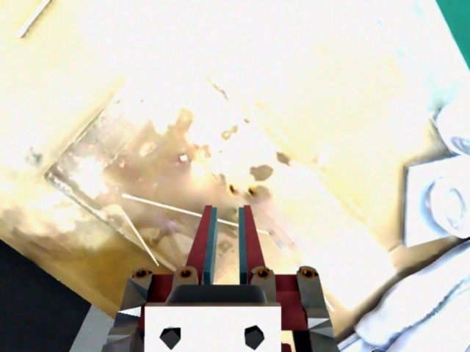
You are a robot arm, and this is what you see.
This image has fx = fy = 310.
[INFO] the long thin stick at (127, 196) sideways correction: Left: 7.3 cm
[INFO] the stained sheet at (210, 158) sideways correction: Left: 1.3 cm
[INFO] pixel (310, 195) sideways correction: Right: 6.1 cm
[INFO] the small white dish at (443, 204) sideways correction: Right: 16.0 cm
